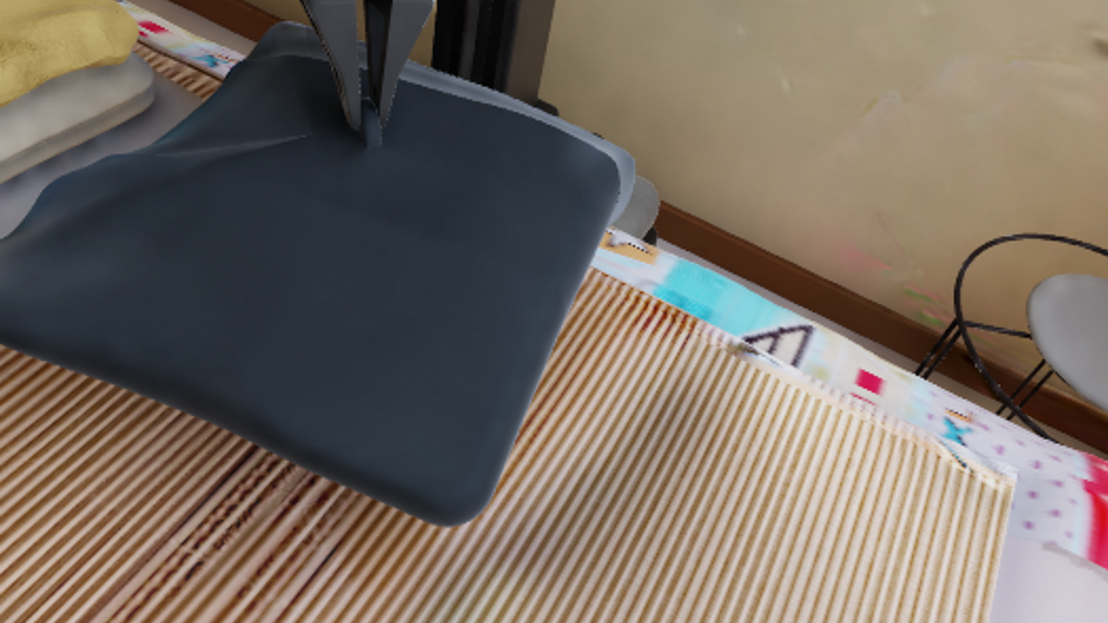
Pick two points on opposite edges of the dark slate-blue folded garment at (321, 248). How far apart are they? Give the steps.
True span: about 23.6 cm
Edge pixels: (105, 158), (554, 345)
Apparent span = sqrt((554 - 105)^2 + (345 - 158)^2) = 486 px
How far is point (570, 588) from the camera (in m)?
0.481
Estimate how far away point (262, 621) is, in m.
0.433
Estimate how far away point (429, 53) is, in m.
1.477
